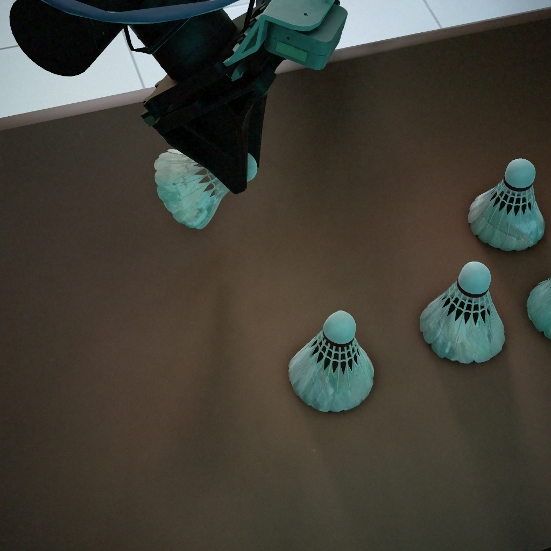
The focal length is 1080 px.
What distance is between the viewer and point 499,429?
77.4cm

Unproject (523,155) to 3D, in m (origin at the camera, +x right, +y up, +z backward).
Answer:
(0.214, 0.104, -0.932)

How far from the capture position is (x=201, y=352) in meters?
0.800

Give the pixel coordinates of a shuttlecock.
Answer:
(183,186)

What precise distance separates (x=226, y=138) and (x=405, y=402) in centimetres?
22.9

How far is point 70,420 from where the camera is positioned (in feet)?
2.499

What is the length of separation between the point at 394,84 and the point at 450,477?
0.384 metres

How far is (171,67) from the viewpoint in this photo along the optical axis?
722 millimetres

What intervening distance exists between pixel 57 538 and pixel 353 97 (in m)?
0.467

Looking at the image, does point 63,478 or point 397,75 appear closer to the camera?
point 63,478

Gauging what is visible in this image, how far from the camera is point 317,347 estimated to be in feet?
2.649

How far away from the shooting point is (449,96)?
0.969m

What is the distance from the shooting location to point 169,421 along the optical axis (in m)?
0.765

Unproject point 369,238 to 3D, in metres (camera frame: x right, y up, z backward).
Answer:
(0.076, 0.030, -0.870)

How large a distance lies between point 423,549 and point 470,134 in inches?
15.15

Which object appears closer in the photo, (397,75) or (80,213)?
(80,213)

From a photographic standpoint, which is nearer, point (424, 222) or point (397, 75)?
point (424, 222)

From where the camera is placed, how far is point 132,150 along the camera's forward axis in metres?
0.912
